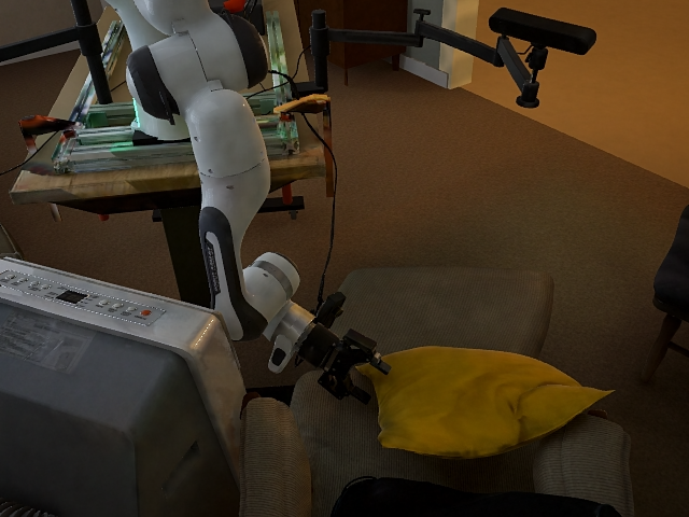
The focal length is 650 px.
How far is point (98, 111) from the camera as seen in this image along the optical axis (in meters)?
1.46

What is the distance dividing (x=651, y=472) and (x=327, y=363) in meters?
1.02

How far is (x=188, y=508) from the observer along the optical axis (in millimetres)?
1054

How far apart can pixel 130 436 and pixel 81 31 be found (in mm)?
918

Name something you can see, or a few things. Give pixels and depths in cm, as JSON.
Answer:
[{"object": "yellow pillow", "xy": [520, 402], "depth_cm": 109.9}]

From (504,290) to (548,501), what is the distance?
0.83m

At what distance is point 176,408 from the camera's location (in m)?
0.94

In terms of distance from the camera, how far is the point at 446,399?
108.8cm

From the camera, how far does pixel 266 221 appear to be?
8.791ft

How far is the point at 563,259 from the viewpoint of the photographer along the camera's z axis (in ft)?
7.95

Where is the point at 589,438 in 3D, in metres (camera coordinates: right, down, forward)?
(0.389, 0.287, 1.031)

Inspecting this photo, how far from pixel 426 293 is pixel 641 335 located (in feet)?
2.85

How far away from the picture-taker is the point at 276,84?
1.55m

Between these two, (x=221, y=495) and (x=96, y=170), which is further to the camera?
(x=96, y=170)

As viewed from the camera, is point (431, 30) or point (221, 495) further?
point (431, 30)

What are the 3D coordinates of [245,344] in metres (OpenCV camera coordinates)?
(-0.320, 0.278, 2.108)

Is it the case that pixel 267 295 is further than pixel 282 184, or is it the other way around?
pixel 282 184

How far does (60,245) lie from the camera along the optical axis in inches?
101.73
